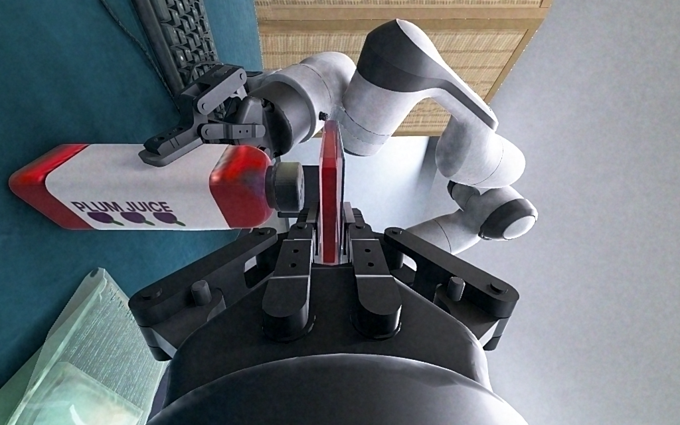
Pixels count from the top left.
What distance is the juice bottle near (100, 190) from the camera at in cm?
I'd estimate 14.9 centimetres.
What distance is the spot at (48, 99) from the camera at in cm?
I'd estimate 16.9 centimetres.
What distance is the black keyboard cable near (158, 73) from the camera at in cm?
I'd estimate 27.1 centimetres.
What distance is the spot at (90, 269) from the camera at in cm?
I'd estimate 19.9 centimetres.
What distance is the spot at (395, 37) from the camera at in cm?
I'd estimate 24.1 centimetres.
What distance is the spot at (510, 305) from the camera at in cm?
I'd estimate 7.2 centimetres.
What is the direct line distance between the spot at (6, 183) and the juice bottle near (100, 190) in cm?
Best guess: 6.1 centimetres.
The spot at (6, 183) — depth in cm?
Estimated at 14.7 centimetres.
